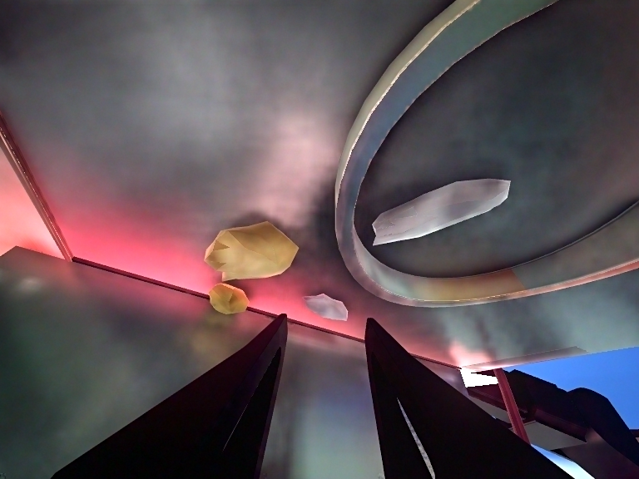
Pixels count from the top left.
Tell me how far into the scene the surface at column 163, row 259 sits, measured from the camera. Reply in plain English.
Approximately 3.4 in.
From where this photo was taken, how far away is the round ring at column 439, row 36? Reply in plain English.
Roughly 1.1 in.
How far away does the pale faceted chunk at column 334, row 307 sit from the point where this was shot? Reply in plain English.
Roughly 3.9 in.
